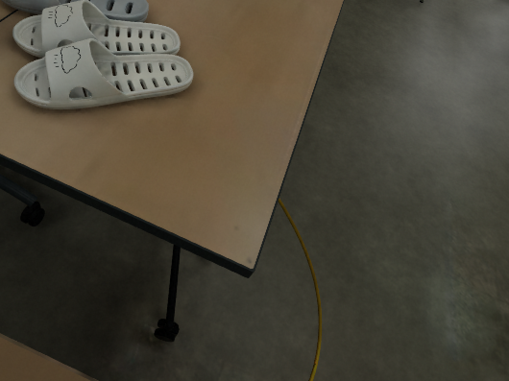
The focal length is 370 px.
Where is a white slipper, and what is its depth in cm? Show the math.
Location: (60, 22)
Opposite edges: (12, 30), (165, 26)
Size in the image = √((165 - 12)² + (30 - 26)²) = 153 px
Real size ≈ 25.2 cm
Distance from the camera = focal length × real size / size in the image = 370 × 25.2 / 153 = 60.9 cm
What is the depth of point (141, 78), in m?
0.609
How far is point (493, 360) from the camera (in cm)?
123.1
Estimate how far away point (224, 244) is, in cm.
48.1
